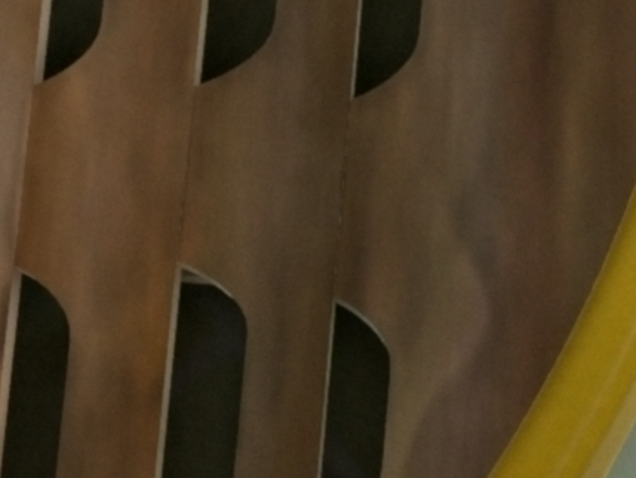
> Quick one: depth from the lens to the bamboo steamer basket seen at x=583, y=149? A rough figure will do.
0.20 m.
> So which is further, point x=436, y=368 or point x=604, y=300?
Point x=436, y=368.
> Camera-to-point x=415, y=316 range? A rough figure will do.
0.20 m.
